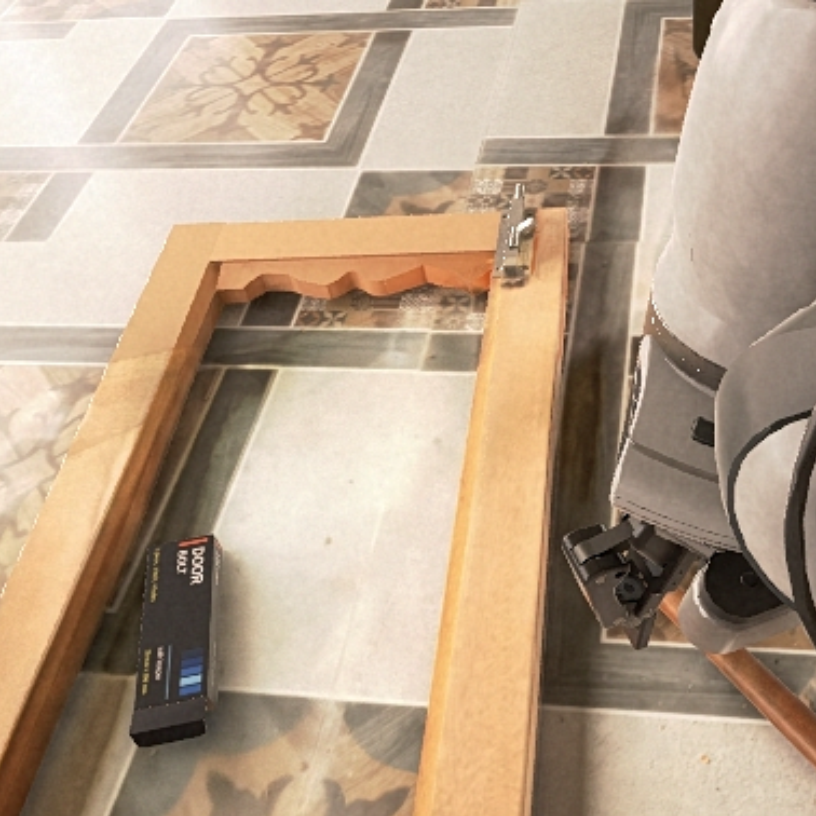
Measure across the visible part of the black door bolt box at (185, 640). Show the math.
Physical span ≈ 5.3 cm
Endpoints: (140, 636), (219, 644)
Apparent span = √((219 − 140)² + (644 − 636)²) = 79 px
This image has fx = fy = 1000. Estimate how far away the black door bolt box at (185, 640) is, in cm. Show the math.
Distance from the camera = focal length × physical span ÷ apparent span = 1000 × 5.3 ÷ 79 = 67.1 cm
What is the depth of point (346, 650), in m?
0.678
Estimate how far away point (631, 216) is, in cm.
95.9
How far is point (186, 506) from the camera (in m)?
0.774
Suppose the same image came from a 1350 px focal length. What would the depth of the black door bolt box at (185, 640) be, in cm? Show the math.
Distance from the camera = focal length × physical span ÷ apparent span = 1350 × 5.3 ÷ 79 = 90.6 cm
